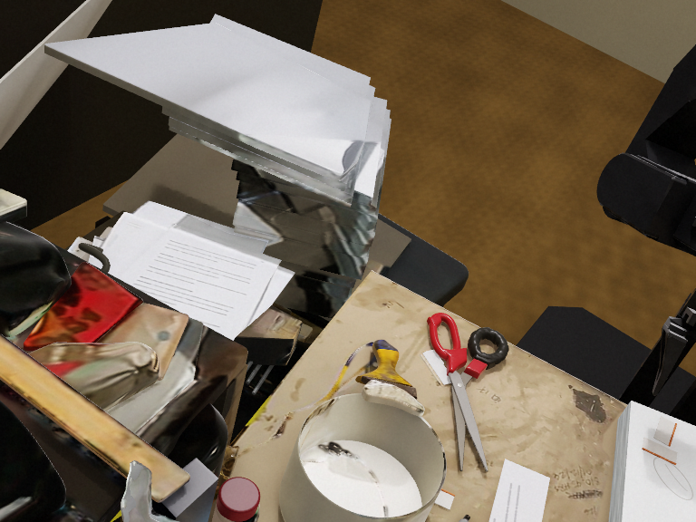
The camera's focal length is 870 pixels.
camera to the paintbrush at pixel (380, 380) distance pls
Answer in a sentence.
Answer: The paintbrush at pixel (380, 380) sits about 936 mm away.
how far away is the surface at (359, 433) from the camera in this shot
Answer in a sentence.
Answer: I'd say 938 mm.
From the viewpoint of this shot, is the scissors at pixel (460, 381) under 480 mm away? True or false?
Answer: False
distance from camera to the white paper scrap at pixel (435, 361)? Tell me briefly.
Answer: Close to 1064 mm.
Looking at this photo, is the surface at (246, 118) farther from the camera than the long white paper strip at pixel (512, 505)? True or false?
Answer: True
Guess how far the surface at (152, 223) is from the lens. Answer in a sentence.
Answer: I'd say 1336 mm.
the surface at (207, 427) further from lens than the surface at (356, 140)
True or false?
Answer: False
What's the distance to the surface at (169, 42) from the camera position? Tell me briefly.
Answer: Estimated at 1397 mm.
